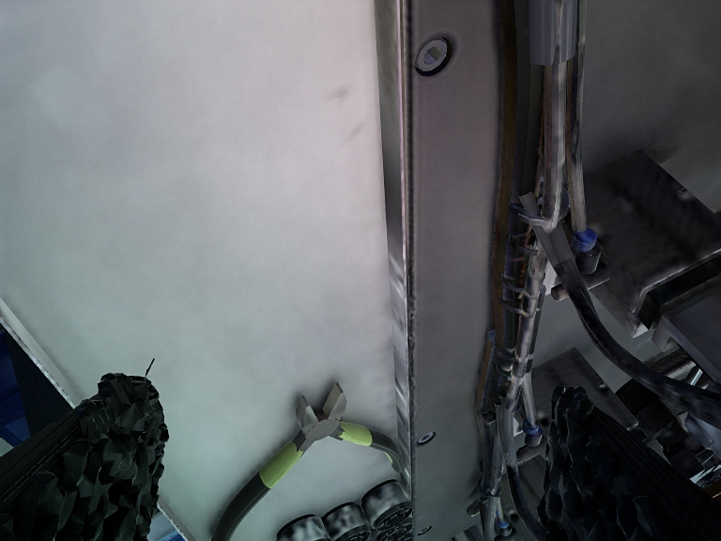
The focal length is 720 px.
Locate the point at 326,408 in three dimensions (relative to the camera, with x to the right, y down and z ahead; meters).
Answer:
(-0.019, 0.076, 0.398)

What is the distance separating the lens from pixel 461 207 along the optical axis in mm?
306

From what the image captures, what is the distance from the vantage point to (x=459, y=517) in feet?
2.142

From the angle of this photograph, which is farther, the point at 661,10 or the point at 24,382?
the point at 24,382

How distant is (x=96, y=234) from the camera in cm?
24.2

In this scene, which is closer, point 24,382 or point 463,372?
point 463,372

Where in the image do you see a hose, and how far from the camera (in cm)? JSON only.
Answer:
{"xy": [704, 401], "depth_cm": 24.7}

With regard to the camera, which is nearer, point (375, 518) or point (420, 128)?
point (420, 128)

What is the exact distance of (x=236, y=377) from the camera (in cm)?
34.4

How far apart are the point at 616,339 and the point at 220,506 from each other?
29.5 cm

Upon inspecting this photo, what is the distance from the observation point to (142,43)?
0.662ft

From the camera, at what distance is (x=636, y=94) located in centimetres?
30.8

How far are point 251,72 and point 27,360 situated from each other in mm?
584

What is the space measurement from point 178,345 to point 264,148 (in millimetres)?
102

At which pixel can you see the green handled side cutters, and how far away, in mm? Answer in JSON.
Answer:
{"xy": [314, 424], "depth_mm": 395}

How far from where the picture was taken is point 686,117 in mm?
342

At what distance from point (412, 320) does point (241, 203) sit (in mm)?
125

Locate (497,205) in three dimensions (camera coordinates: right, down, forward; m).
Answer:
(0.060, -0.029, 0.318)

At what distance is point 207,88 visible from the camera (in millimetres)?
223
